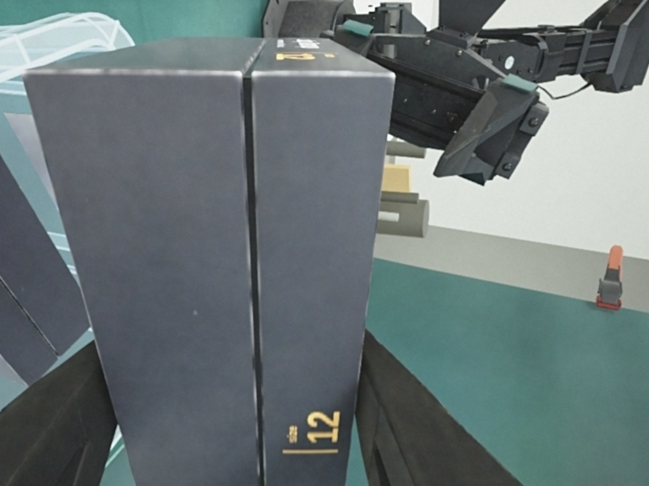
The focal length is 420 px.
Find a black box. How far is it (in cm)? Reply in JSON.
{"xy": [215, 143], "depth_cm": 6.3}
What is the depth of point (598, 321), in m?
0.694
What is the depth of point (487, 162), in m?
0.270
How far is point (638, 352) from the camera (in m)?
0.632
